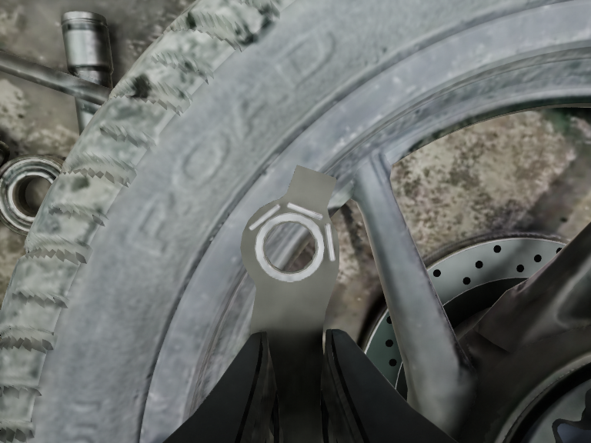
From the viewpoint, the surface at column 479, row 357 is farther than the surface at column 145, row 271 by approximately 66 mm.
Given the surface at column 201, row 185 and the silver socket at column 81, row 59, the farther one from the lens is the silver socket at column 81, row 59.
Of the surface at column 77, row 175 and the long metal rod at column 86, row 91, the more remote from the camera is the long metal rod at column 86, row 91.
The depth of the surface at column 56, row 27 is 283 mm.
